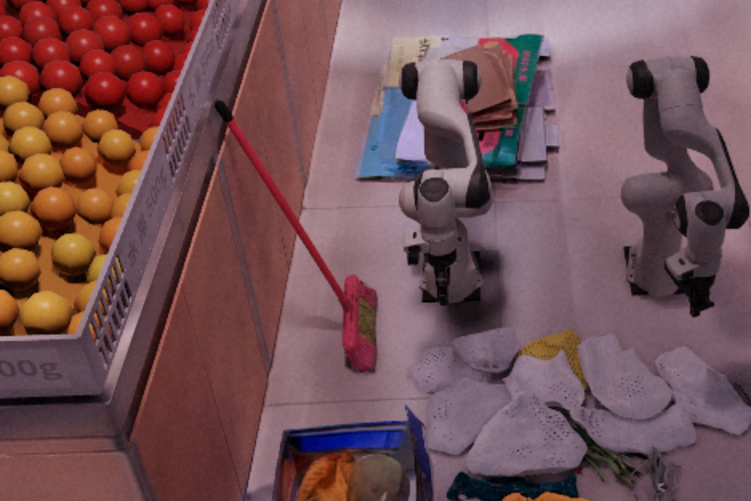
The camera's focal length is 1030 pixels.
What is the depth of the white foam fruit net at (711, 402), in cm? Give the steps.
True span ~ 30.1 cm
Opposite edges: (665, 352), (740, 433)
Span in the image = sqrt((740 - 665)**2 + (433 - 352)**2) = 110 px
Distance from the camera = focal length * true span / span in the image = 1030 * 30.1 / 110 = 281.8 cm
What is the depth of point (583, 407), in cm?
261.3
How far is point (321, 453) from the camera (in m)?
2.452
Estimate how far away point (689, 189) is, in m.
2.794
